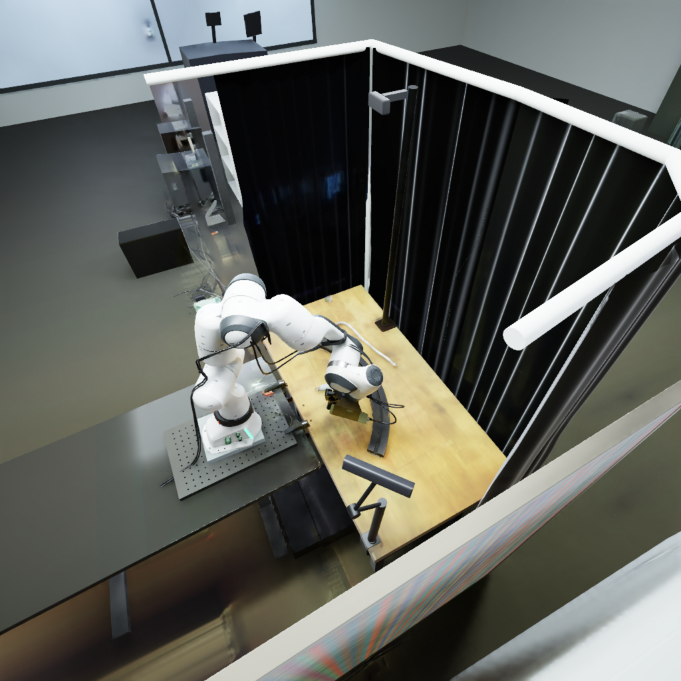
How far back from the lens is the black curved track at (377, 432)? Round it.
1.5 m
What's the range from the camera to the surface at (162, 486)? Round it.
1.5 m
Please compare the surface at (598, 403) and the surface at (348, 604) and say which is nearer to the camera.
the surface at (348, 604)
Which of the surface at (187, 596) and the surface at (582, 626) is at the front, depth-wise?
the surface at (582, 626)
